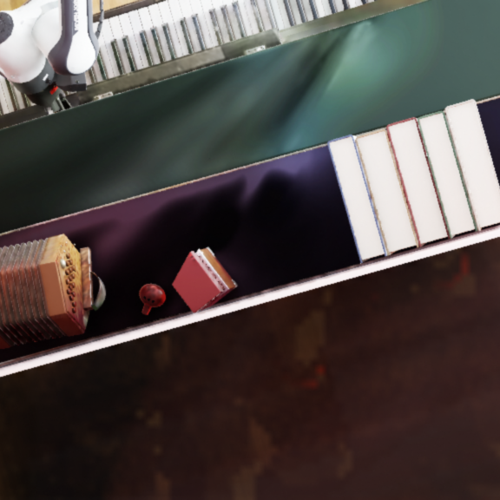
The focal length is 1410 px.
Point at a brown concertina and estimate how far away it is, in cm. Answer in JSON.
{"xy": [26, 279], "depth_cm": 248.9}
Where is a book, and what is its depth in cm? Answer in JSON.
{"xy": [485, 192], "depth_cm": 221.3}
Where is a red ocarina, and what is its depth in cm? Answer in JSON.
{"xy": [148, 297], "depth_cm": 258.5}
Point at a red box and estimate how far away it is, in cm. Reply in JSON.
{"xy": [196, 278], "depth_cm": 244.5}
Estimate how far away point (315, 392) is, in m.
3.89
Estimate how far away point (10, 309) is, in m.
2.50
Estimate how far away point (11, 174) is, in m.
2.65
